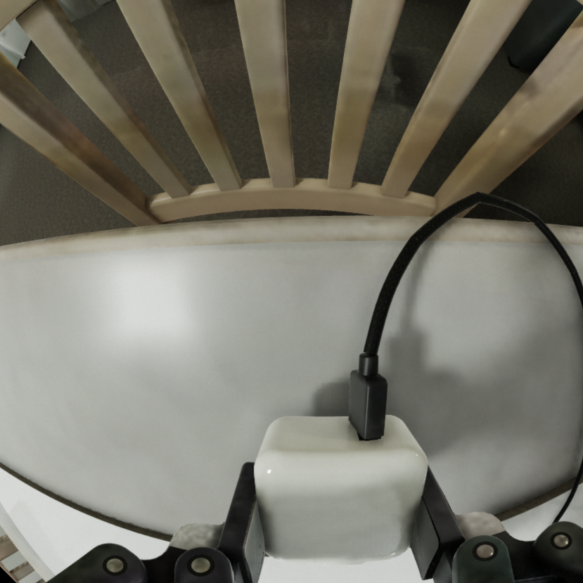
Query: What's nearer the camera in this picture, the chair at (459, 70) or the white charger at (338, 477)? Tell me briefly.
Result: It looks like the white charger is nearer.
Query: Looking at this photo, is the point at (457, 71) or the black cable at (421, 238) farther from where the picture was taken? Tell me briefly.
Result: The point at (457, 71).
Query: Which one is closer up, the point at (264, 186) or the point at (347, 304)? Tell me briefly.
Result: The nearer one is the point at (347, 304).
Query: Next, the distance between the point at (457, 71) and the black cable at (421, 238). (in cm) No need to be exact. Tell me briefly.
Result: That's roughly 14 centimetres.
